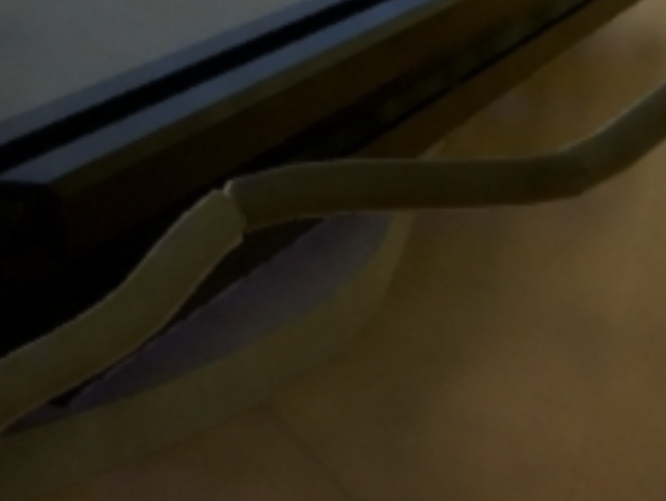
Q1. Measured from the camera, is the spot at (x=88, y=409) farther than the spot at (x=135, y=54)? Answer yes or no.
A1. No

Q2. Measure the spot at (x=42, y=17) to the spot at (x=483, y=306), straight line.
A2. I get 21.1 centimetres.

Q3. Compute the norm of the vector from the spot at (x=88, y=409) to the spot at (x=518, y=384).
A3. I get 4.5 centimetres.

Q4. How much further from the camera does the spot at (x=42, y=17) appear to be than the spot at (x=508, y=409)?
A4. Roughly 22.4 centimetres.

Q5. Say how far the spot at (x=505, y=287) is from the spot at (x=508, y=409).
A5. I'd say 4.2 centimetres.

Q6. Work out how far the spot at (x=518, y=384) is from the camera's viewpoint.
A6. I'd estimate 20.0 centimetres.

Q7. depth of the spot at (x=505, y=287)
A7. That's 23.4 centimetres.

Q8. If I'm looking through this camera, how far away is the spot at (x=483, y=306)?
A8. I'd say 22.7 centimetres.

